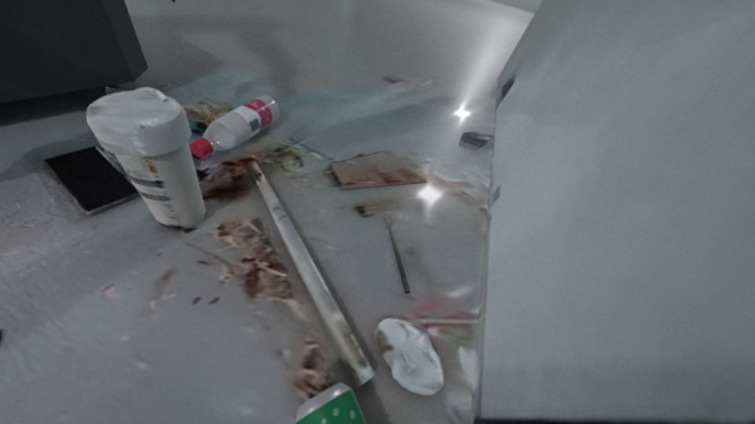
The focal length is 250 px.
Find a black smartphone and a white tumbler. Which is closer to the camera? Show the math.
Black smartphone: at (91, 176), depth ≈ 41.7 cm
White tumbler: at (163, 184), depth ≈ 32.1 cm
Comparison: 32.1 < 41.7
Closer to the camera: white tumbler
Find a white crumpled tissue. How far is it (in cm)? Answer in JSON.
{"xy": [404, 361], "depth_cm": 29.8}
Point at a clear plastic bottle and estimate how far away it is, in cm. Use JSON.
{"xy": [249, 124], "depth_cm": 54.6}
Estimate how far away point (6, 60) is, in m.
0.427
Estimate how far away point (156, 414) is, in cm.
25.0
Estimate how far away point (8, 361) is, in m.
0.255
